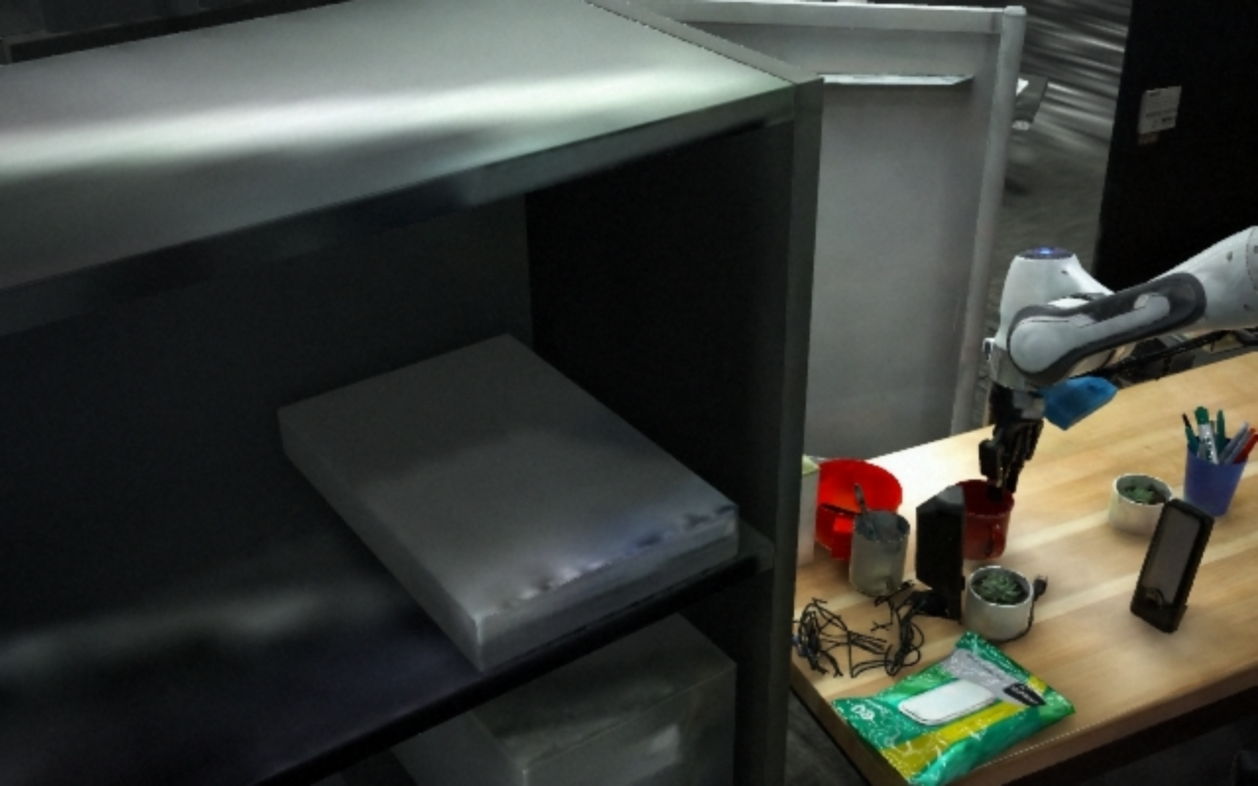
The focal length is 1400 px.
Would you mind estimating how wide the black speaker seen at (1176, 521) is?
0.06 meters
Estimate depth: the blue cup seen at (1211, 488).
1.96 meters
